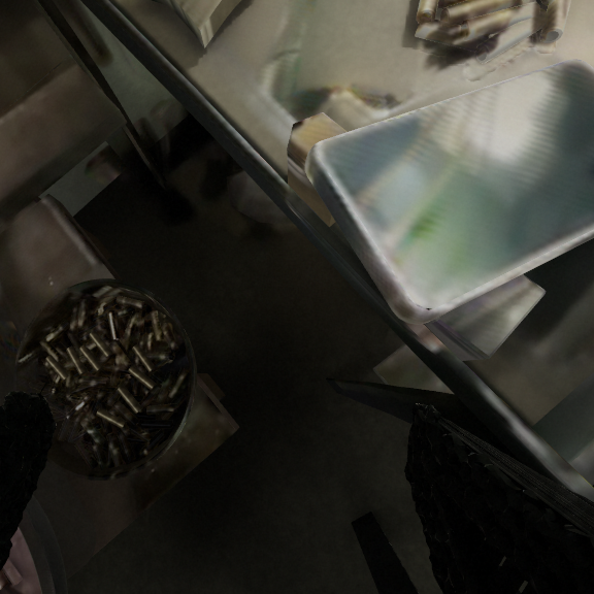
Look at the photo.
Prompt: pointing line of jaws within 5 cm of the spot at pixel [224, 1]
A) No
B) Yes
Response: A)

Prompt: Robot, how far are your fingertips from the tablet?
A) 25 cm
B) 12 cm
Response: B)

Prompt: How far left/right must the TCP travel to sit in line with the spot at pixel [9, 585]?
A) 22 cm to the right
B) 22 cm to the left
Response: B)

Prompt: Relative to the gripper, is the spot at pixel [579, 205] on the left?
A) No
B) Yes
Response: A)

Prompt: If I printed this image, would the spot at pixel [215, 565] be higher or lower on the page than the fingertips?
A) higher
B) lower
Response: B)

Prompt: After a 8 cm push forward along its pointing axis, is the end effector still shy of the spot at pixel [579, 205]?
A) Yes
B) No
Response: B)

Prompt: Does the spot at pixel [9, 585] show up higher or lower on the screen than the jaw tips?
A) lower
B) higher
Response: A)

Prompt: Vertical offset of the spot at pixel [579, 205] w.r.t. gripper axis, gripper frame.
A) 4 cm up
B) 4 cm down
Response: A)

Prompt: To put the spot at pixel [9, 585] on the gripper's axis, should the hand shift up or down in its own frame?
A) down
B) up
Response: A)

